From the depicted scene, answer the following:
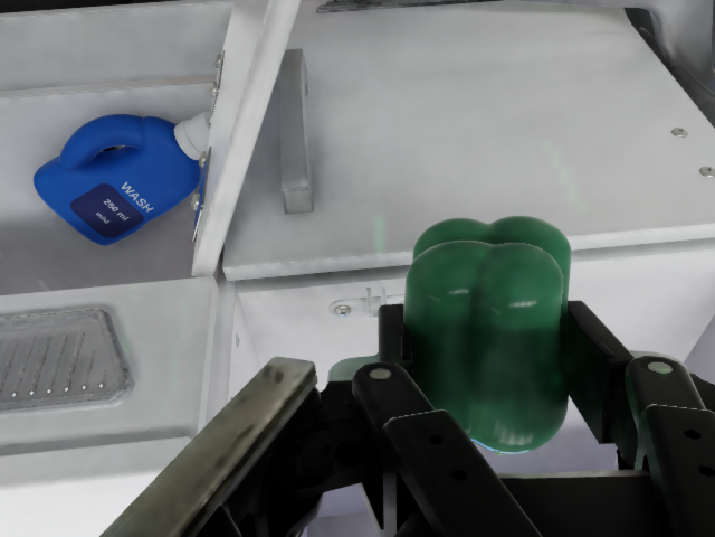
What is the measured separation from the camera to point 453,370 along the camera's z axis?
5.73 inches

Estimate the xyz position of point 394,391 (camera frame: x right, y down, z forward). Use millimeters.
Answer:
(7, 24, 116)

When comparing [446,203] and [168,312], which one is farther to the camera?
[446,203]

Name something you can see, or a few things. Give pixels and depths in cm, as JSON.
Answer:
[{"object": "blue detergent bottle", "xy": [92, 188], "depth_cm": 40.0}, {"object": "open cabinet door", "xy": [272, 30], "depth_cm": 19.1}, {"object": "green bell pepper", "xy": [476, 365], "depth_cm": 14.3}]

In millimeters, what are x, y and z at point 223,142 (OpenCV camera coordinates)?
(-52, -49, 239)

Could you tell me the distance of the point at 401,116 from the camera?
33.0 centimetres

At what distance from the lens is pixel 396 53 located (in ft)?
1.233

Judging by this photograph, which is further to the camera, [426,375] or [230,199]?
[230,199]

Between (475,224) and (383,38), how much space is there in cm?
27.6

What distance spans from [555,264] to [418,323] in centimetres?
3.4

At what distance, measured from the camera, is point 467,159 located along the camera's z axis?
303 mm

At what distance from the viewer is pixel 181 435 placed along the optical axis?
21.2 cm

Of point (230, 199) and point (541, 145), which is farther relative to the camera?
point (541, 145)

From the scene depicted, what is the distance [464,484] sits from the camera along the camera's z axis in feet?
0.276

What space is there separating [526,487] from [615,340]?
59 mm

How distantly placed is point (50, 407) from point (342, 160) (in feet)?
0.559

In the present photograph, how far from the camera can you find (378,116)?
0.331 m

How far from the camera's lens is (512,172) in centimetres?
29.5
